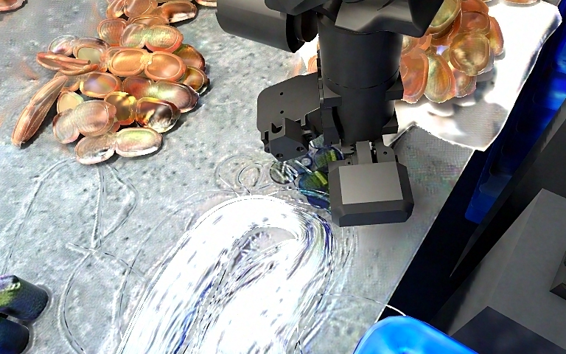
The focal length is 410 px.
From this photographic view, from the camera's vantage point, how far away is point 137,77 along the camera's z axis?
52.2 cm

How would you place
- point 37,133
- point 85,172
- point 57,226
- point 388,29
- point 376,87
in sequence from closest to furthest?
point 388,29 < point 376,87 < point 57,226 < point 85,172 < point 37,133

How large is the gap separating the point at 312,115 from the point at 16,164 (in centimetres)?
40.4

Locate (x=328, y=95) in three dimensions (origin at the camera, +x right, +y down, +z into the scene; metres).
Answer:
(0.033, -0.059, 0.301)

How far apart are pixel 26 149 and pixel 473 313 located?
21.85 inches

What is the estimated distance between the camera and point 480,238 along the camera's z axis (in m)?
0.856

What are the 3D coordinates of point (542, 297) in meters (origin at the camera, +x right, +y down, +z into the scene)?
(0.228, 0.106, 0.363)

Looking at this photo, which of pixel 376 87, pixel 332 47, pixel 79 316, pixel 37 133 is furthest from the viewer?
pixel 37 133

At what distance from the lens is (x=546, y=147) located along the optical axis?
0.579 meters

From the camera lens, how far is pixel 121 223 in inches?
17.74

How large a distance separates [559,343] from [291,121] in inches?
11.38

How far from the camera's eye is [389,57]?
10.58 inches

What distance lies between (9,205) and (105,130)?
0.140 metres

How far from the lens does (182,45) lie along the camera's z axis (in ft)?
1.812

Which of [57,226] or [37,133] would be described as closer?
[57,226]

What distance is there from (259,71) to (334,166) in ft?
0.783

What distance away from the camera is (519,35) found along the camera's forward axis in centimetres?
52.2

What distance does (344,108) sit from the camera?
12.12 inches

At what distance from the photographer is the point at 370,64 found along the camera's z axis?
0.268 metres

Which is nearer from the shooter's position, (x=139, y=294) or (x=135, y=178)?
(x=139, y=294)

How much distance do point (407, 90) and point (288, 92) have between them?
0.195 meters

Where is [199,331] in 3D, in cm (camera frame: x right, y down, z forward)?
(-7.7, 14.3, 38.1)

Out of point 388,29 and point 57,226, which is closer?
point 388,29
